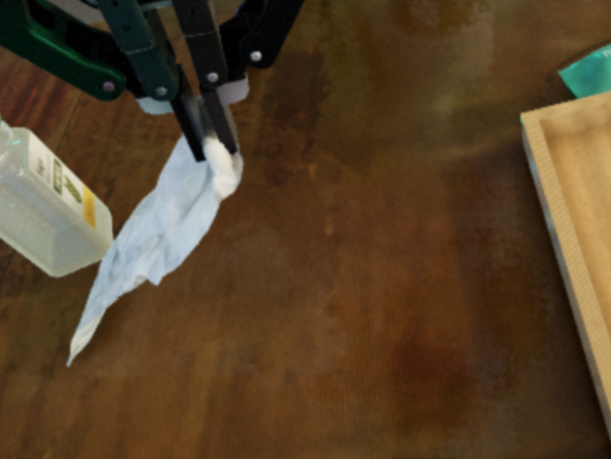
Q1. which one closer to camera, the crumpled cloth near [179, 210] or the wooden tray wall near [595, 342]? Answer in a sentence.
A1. The wooden tray wall is closest.

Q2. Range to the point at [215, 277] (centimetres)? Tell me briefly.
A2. Somewhere near 36.5 centimetres.

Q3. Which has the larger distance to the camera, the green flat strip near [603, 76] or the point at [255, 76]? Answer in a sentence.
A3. It's the point at [255, 76].

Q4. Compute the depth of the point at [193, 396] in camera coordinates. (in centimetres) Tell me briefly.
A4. Approximately 32.3 centimetres.

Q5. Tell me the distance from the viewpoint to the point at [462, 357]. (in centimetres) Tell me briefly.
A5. 28.0 centimetres or so.

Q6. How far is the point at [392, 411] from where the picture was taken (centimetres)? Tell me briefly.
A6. 27.8 centimetres or so.

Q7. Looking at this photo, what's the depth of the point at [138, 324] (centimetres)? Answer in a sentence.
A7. I'd estimate 36.5 centimetres.

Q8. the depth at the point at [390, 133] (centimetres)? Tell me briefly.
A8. Roughly 38.4 centimetres.

